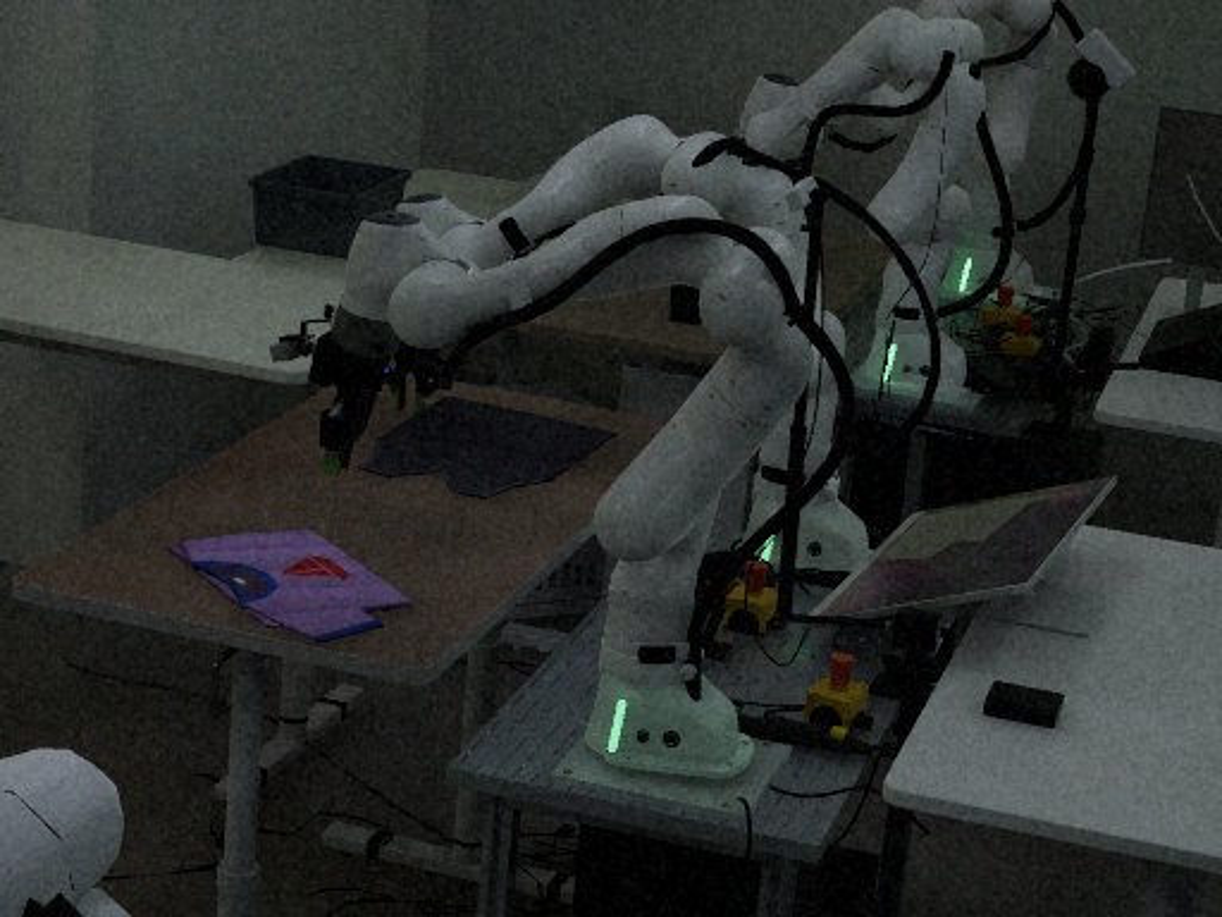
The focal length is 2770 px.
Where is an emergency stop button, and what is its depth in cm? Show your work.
Location: (836, 696)
Edges: (806, 692), (868, 692)
Apparent size = 868 - 806 = 62 px
Real size ≈ 8.8 cm
Depth = focal length * real size / apparent size = 2770 * 8.8 / 62 = 393.2 cm
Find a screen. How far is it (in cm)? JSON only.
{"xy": [1037, 528], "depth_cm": 423.5}
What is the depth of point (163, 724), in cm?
539.3
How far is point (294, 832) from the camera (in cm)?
496.8
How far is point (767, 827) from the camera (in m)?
3.53
